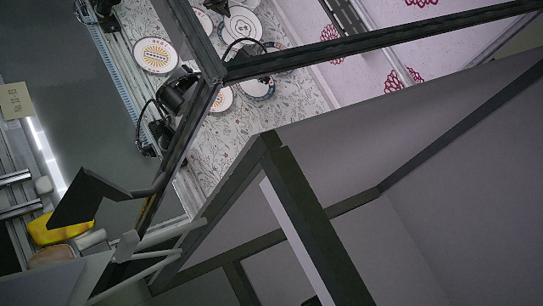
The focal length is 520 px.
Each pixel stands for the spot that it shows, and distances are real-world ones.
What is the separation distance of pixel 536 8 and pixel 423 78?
0.51 meters

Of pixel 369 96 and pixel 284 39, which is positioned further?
pixel 284 39

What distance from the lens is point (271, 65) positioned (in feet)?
2.99

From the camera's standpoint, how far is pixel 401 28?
1102 millimetres

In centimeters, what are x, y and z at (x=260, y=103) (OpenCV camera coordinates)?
(-4.3, -20.2, 211.2)

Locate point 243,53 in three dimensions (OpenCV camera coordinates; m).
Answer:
(-0.091, -0.327, 1.707)

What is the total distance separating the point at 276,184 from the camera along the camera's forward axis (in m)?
0.82

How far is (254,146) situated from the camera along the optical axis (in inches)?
33.51

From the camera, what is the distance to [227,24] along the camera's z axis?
80.56 inches

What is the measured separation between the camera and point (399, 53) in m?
1.92

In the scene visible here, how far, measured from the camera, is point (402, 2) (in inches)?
72.17

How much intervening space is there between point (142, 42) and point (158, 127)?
38.1 centimetres

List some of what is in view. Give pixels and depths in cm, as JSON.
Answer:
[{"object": "white plate", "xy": [243, 15], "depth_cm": 210.6}, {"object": "beige card", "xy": [11, 107], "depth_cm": 170.4}]

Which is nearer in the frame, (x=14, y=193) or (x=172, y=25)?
(x=172, y=25)

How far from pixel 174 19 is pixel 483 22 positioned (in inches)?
30.74

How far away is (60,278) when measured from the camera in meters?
1.12

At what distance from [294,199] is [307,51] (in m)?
0.32

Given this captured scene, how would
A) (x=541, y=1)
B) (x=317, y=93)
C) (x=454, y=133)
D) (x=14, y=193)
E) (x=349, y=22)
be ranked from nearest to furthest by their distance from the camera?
(x=541, y=1) → (x=14, y=193) → (x=454, y=133) → (x=349, y=22) → (x=317, y=93)
